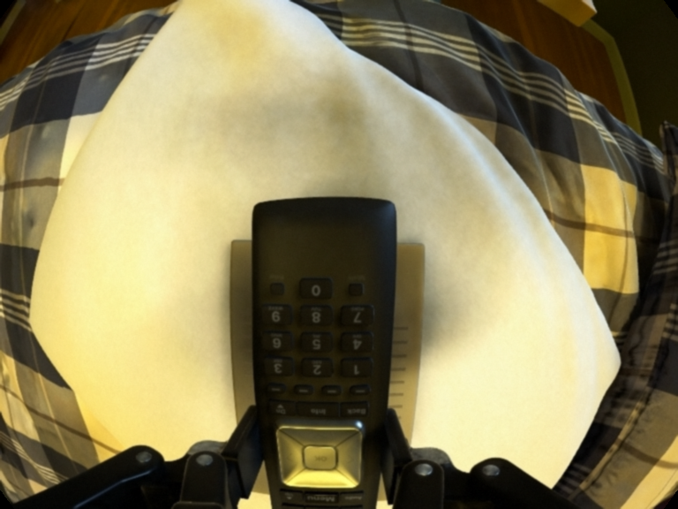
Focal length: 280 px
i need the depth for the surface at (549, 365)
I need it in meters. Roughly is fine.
Approx. 0.16 metres.
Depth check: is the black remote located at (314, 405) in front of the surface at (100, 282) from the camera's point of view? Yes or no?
Yes.
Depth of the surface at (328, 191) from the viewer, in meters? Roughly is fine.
Approx. 0.15 metres.
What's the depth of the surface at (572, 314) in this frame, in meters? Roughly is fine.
Approx. 0.17 metres.
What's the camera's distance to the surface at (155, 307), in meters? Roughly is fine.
Approx. 0.15 metres.
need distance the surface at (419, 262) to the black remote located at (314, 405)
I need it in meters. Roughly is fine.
Approx. 0.09 metres.
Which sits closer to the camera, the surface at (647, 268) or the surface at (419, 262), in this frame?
The surface at (419, 262).
